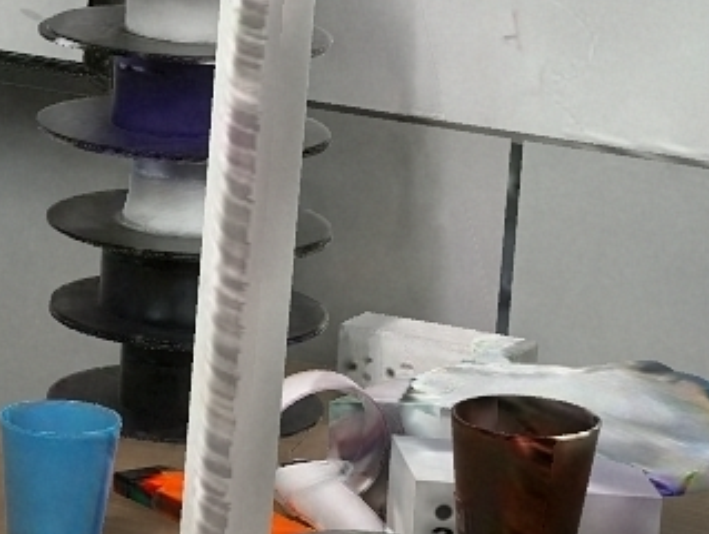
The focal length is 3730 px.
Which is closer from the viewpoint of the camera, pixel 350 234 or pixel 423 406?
pixel 423 406

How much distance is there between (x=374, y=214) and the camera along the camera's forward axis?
280.9 cm

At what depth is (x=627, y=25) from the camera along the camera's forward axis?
2.69 meters

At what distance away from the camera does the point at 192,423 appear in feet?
4.40

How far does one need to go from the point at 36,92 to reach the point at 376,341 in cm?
38.1

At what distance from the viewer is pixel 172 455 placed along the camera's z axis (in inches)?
100.76

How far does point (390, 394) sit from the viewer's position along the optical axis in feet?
8.06

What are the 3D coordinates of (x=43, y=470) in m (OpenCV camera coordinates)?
(-0.192, 0.125, 2.294)

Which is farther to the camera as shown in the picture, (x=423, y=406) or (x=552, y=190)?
(x=552, y=190)

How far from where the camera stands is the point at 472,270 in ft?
9.13

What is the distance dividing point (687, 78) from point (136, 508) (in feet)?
1.77

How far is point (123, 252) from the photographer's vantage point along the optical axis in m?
2.56

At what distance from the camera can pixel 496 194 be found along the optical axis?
2.76m

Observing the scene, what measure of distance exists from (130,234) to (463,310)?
31.8 centimetres

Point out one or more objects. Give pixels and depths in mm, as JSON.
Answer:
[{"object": "white ring shaped gadget", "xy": [338, 483], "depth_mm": 2358}, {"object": "brown cup", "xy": [530, 459], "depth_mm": 2175}]

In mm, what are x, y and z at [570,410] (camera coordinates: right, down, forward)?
(130, 86, 2246)

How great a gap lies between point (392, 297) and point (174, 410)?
0.838ft
